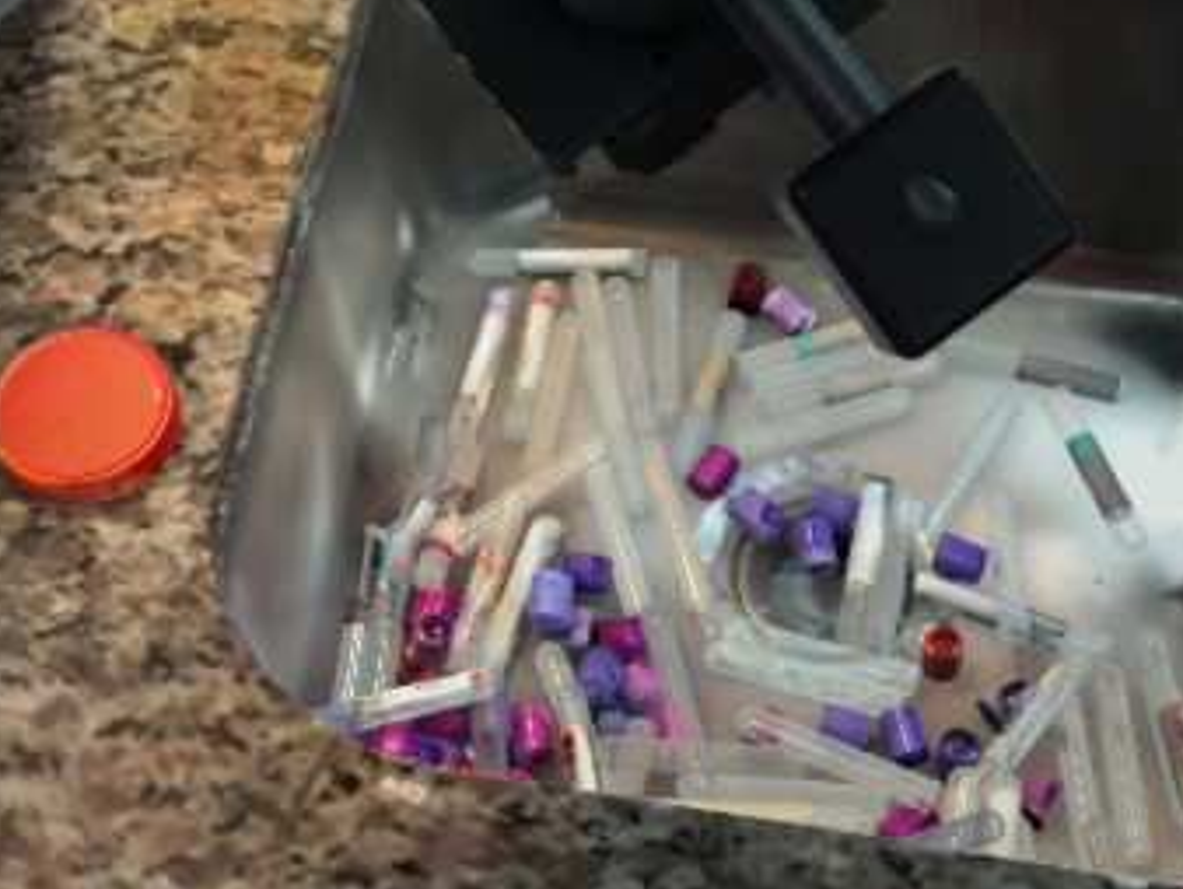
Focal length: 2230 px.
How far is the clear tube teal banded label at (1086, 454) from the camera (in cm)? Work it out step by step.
Actual size ≈ 7.8 cm
Endpoints: (1050, 388), (1140, 552)
Size in the image = √((1140 − 1050)² + (552 − 388)²) = 187 px
Depth = focal length × actual size / size in the image = 2230 × 7.8 / 187 = 93.0 cm
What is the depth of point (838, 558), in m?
0.919
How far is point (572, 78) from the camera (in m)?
0.453
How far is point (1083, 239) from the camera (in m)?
0.959
